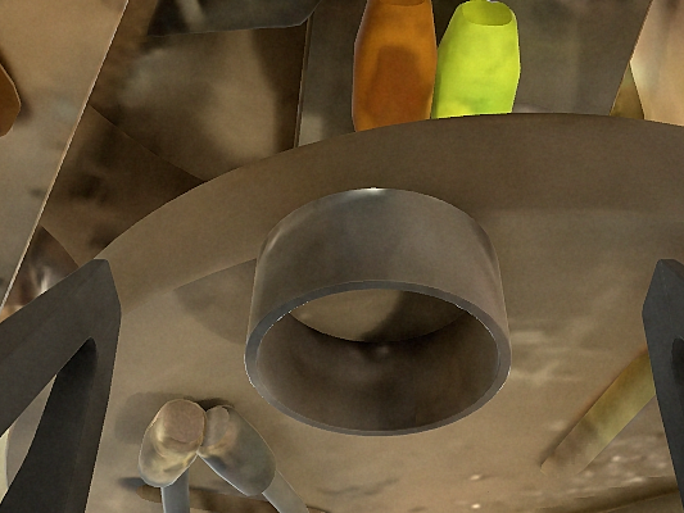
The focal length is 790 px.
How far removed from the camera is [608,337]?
0.717 feet

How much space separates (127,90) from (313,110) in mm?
237

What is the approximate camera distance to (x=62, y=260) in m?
0.704

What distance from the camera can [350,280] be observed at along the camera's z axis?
0.161 meters

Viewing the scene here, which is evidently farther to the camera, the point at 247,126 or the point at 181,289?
the point at 247,126

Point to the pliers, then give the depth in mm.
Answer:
(216, 430), 237 mm

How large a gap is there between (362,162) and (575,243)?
0.189ft

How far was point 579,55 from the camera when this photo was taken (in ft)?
2.429

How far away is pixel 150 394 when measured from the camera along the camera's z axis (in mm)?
244

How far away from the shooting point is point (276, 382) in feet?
0.639

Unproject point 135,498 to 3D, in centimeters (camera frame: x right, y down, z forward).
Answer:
(-7.6, 8.9, 29.5)

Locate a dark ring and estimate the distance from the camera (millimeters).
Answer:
(366, 240), 168 millimeters

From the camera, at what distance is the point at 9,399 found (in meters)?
0.107

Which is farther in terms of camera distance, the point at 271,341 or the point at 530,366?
the point at 530,366

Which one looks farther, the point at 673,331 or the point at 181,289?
the point at 181,289

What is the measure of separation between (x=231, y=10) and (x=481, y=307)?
581 millimetres

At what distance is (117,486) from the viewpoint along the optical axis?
0.948 ft

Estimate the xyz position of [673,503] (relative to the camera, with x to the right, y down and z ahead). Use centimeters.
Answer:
(11.9, 8.9, 28.2)

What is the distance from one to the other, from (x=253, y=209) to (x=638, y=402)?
13.5cm
